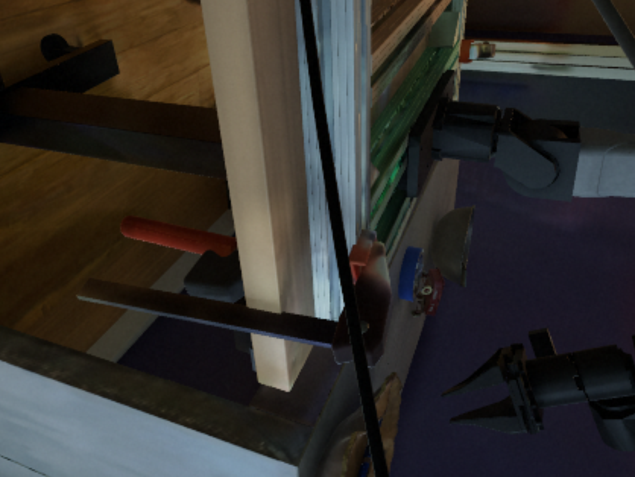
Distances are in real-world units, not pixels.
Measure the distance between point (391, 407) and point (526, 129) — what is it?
1.500ft

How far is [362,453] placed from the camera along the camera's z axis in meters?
0.802

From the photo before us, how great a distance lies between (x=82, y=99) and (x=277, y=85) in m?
0.593

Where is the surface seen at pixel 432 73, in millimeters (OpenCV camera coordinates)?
(136, -196, 652)

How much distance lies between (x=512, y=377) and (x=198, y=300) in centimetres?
43.1

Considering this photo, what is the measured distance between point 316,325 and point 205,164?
1.199ft

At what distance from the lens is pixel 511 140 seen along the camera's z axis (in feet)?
1.796

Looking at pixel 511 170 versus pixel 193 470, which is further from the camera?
pixel 193 470

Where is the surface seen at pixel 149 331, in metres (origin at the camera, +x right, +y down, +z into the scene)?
(-0.440, 0.243, 1.457)

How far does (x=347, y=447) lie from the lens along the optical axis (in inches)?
23.93

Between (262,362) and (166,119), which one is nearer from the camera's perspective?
(262,362)

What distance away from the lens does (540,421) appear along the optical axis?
2.224ft

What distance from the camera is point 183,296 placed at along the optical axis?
42.4 cm

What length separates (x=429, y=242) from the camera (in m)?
1.270

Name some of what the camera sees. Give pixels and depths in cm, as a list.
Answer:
- blue tape roll [412,278]: 95.5 cm
- metal bowl [458,240]: 125.1 cm

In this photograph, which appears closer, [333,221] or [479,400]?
[333,221]

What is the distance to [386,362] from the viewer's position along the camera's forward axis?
990mm

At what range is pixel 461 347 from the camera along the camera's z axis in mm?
1390
